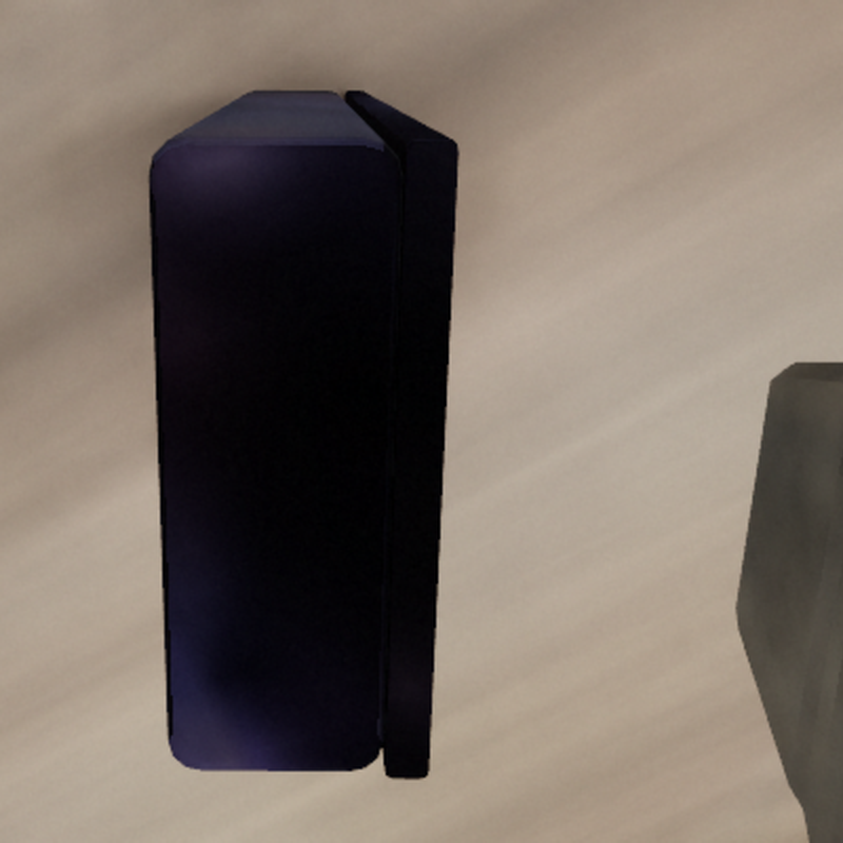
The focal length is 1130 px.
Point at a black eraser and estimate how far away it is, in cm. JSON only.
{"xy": [279, 407], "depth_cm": 9.1}
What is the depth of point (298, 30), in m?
0.212
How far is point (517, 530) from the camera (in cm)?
24.3
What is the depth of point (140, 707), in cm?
25.6
